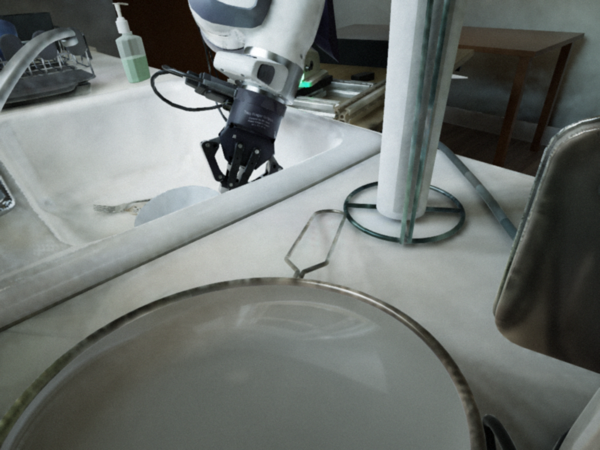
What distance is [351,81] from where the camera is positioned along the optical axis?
41.73 inches

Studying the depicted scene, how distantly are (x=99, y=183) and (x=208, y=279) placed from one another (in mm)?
647

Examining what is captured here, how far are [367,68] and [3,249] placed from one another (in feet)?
4.195

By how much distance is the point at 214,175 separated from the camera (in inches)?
21.05

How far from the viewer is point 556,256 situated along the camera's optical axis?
0.554 ft

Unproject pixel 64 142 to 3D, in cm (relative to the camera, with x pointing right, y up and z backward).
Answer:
(-48.5, 16.9, -77.9)

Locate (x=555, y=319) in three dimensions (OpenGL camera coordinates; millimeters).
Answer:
(125, -46, -185)

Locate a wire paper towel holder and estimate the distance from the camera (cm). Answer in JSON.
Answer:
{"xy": [442, 30], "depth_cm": 25.5}

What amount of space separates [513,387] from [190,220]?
0.301m

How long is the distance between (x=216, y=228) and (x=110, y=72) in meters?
0.968

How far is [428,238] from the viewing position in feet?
1.160

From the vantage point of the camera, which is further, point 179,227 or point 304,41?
point 304,41

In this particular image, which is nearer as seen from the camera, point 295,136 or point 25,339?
point 25,339

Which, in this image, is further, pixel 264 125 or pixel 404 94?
pixel 264 125

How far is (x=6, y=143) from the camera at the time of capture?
0.709 m

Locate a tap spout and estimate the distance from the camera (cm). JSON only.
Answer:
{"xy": [47, 38], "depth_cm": 55.7}

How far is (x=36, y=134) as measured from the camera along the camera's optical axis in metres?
0.744

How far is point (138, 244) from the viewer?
1.147 ft

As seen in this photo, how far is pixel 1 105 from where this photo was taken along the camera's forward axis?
0.501 meters
